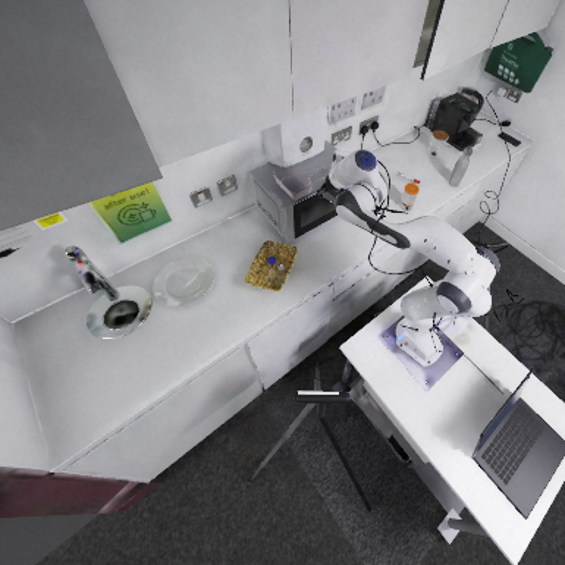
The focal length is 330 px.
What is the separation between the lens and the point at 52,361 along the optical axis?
140.9 centimetres

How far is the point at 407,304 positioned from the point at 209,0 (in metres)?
1.05

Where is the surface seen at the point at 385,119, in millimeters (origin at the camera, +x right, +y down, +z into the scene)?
(608, -980, 1745)

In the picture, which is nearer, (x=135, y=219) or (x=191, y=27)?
(x=191, y=27)

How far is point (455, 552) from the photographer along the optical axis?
1.72 metres

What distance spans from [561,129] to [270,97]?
79.86 inches

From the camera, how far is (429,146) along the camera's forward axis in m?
1.89

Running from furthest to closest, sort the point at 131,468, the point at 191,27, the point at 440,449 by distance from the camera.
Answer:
the point at 131,468 > the point at 440,449 > the point at 191,27

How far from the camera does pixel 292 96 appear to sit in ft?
3.21

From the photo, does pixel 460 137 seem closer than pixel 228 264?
No

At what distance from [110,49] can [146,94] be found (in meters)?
0.11

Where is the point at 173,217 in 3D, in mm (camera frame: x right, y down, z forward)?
(-438, -302, 1503)

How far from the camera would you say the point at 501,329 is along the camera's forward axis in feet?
7.18

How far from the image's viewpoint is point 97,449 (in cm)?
132.4

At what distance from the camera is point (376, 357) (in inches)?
58.02

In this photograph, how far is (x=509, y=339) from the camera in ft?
7.04

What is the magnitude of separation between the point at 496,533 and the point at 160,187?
1.71 m
